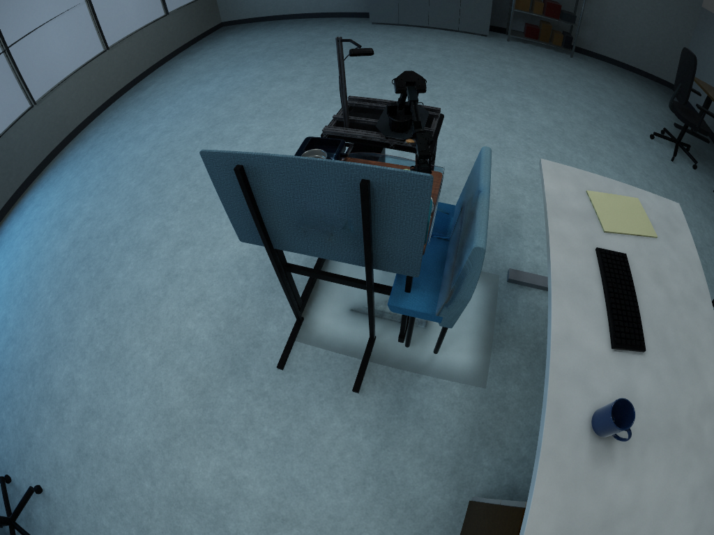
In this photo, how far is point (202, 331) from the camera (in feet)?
5.55

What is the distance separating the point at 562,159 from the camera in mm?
2357

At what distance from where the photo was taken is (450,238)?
1394mm

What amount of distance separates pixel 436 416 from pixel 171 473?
1.25m

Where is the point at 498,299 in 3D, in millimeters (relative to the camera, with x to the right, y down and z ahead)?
(736, 164, 1705)

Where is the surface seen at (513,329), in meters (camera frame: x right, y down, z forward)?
(0.779, 0.307, 1.603)

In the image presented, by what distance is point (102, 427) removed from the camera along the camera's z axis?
1.37 metres

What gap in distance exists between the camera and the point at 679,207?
108.0 cm

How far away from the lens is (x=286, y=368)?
1.57 metres

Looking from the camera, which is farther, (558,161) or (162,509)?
(558,161)

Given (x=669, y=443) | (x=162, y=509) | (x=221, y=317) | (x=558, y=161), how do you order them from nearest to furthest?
(x=669, y=443) < (x=162, y=509) < (x=221, y=317) < (x=558, y=161)

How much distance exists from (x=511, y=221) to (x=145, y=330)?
226.3 centimetres

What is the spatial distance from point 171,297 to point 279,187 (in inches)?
50.35

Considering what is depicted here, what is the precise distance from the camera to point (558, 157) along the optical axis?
7.799 feet

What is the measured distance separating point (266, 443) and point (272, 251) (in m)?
0.84

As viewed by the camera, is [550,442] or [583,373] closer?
[550,442]

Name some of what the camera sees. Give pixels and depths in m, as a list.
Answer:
- blue mug [617, 423]: 0.646 m
- computer keyboard [613, 266]: 0.914 m

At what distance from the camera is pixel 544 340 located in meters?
1.55
